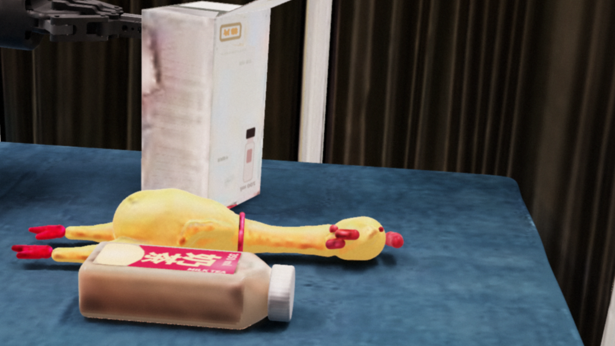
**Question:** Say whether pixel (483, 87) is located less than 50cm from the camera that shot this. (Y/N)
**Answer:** N

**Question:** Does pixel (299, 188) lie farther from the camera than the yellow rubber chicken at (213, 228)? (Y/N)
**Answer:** Y

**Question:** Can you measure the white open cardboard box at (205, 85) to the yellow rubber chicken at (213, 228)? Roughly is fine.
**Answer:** About 16cm

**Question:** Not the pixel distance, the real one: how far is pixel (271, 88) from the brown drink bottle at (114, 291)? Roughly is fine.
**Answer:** About 72cm

